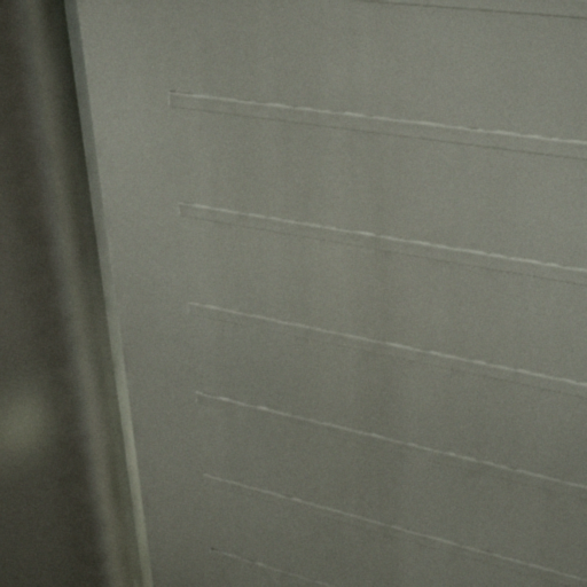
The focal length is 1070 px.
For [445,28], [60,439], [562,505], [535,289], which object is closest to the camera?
[445,28]

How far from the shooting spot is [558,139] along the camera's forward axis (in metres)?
0.430

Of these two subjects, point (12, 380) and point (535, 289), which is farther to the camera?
point (12, 380)

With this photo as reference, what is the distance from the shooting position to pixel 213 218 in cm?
52.2

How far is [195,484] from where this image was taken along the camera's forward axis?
618 mm

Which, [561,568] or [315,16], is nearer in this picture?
[315,16]

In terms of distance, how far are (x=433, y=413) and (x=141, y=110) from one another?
0.204m

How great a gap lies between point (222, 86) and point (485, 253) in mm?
141

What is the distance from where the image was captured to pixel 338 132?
472mm

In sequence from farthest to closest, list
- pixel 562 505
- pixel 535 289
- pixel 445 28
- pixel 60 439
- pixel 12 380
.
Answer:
pixel 60 439, pixel 12 380, pixel 562 505, pixel 535 289, pixel 445 28

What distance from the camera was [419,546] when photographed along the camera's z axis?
566mm

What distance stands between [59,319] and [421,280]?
0.219 meters

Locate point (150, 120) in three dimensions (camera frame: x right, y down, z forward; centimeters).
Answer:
(-6.9, -8.3, 51.3)

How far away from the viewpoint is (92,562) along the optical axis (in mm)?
680

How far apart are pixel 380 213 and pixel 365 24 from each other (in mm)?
86

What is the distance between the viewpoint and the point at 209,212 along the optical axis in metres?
0.521

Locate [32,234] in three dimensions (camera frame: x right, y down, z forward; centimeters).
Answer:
(-13.8, -3.1, 56.5)

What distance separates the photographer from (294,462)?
22.69 inches

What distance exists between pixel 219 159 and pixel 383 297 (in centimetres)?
10.2

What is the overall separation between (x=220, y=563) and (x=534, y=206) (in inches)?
12.28

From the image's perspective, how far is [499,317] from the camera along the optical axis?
481mm

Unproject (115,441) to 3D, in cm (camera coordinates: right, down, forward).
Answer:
(-11.0, 9.2, 65.8)

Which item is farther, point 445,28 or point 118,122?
point 118,122
